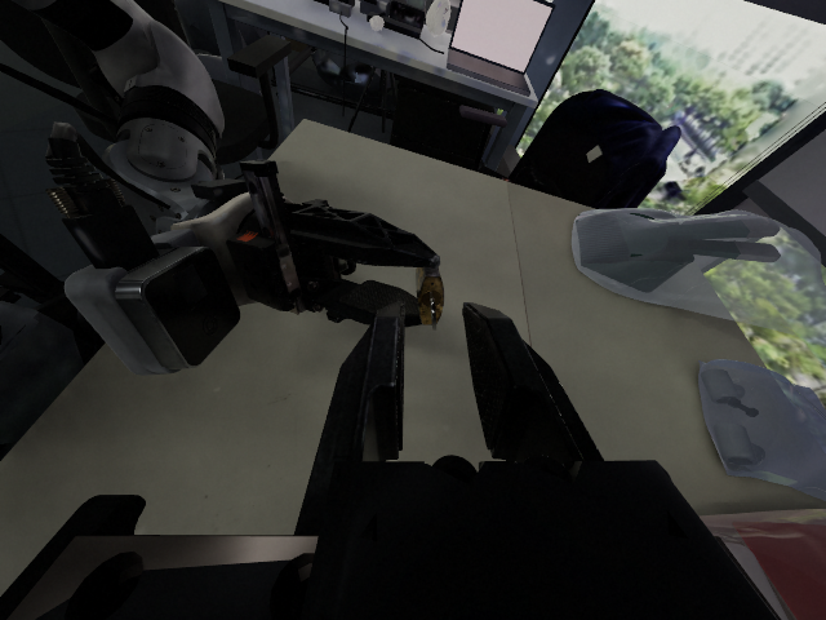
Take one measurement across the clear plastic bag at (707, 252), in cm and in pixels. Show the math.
Physical size ≈ 15.9 cm
Opposite edges: (693, 311), (717, 213)
Size in pixels = sqrt((717 - 693)^2 + (311 - 213)^2) = 101 px
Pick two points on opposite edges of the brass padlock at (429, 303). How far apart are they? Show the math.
Physical size ≈ 2.6 cm
Opposite edges: (429, 267), (429, 325)
Size in pixels = 325 - 267 = 58 px
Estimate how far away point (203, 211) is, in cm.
16.5
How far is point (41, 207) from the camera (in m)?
1.126
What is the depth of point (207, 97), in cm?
24.7
